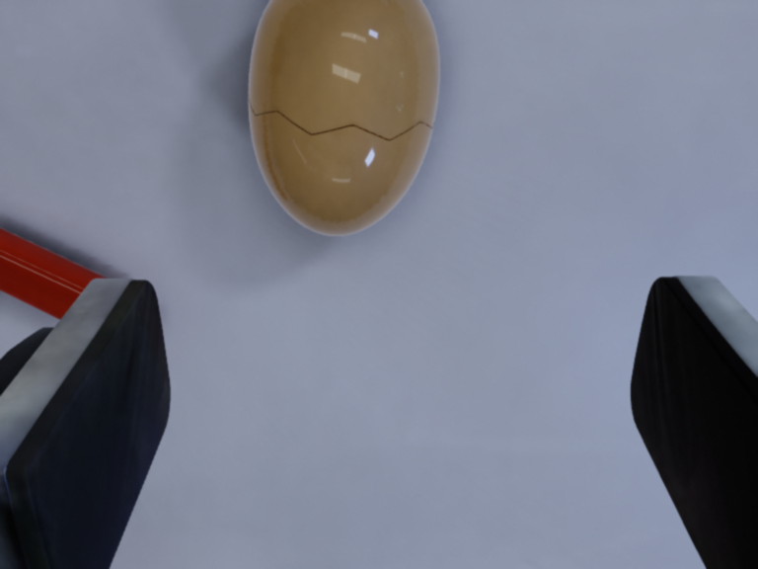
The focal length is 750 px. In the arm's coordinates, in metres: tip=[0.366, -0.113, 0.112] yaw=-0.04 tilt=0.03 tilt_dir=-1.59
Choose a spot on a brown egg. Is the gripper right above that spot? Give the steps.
Brown egg: pixel (372, 178)
Where the gripper would land: (392, 147)
Gap right in the image ≈ -0.005 m
Gap up in the image ≈ -0.007 m
Image right, in the arm's axes = (cos(yaw), sin(yaw)) = (cos(-0.04), sin(-0.04)) = (0.999, -0.040)
Image up, in the arm's axes = (-sin(yaw), cos(yaw)) = (0.040, 0.999)
Move = gap right × image right + gap up × image up = -0.005 × (0.999, -0.040) + (-0.007) × (0.040, 0.999) = (-0.005, -0.007) m
Target = tip + move = (0.366, -0.113) + (-0.005, -0.007) = (0.361, -0.120) m
Distance to move = √((-0.005)² + (-0.007)²) = 0.009 m
Lined up (within 0.02 m)? 0.009 < 0.02, so yes
